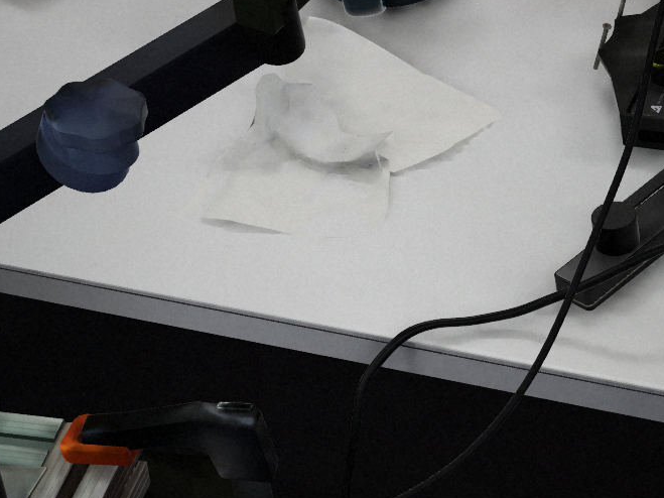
* **the black cable at <496, 318> ↔ the crumpled white tissue at <294, 172> distance (metres):** 0.19
* **camera depth of the black cable at <496, 318> (metres):** 1.61
* **Euclidean distance the surface at <428, 425> to the surface at <564, 96> (metres):** 0.99
* **the crumpled white tissue at <294, 172> depth from viewpoint (metres):** 1.74
* **the surface at <223, 474> depth (from camera) (metres):** 1.51
